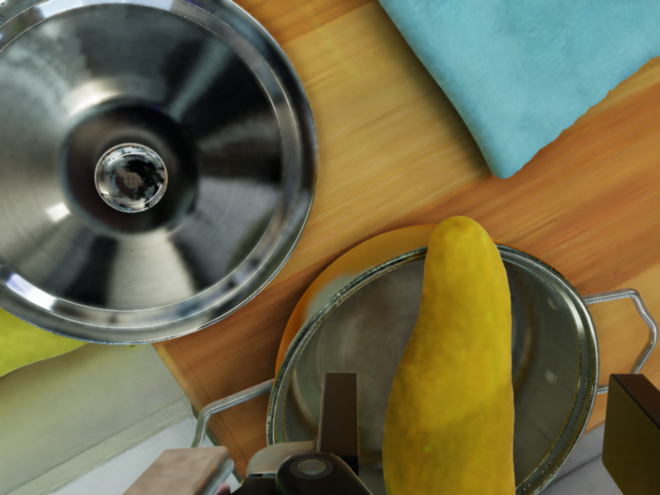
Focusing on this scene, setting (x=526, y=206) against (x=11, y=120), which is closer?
(x=11, y=120)

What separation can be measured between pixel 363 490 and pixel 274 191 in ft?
0.361

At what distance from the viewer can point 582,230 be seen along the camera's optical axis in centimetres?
23.8

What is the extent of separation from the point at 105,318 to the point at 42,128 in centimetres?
5.4

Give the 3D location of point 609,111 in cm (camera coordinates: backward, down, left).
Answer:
(-22.6, -4.1, -8.4)

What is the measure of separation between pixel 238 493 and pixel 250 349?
0.333 feet

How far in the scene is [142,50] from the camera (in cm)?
18.3

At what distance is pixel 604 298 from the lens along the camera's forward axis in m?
0.217

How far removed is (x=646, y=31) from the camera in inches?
8.10

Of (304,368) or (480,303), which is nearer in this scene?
(480,303)

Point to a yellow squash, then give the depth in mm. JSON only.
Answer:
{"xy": [457, 358], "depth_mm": 182}

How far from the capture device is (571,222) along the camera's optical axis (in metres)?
0.236

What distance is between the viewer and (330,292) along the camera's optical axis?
0.198m

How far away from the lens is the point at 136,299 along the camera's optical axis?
0.675 ft

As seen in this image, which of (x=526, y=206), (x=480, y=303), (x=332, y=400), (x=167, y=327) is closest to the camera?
(x=332, y=400)

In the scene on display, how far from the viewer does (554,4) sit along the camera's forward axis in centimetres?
19.3

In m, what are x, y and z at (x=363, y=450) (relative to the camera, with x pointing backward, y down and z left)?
(-0.242, 0.066, -0.011)

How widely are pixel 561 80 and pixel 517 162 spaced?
0.025m
